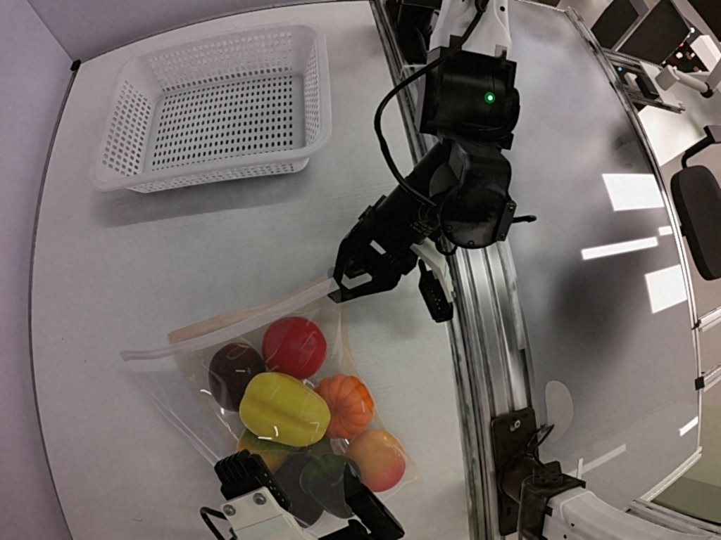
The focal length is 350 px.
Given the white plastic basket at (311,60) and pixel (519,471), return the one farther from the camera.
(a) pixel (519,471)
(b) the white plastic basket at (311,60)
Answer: (b)
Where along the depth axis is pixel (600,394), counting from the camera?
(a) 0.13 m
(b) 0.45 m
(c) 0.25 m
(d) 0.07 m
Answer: (b)
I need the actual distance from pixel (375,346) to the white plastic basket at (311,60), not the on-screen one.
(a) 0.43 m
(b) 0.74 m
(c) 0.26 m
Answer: (a)
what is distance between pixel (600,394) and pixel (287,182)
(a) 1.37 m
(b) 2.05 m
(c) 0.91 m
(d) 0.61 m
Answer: (d)
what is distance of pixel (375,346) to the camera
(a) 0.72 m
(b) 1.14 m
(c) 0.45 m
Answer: (c)
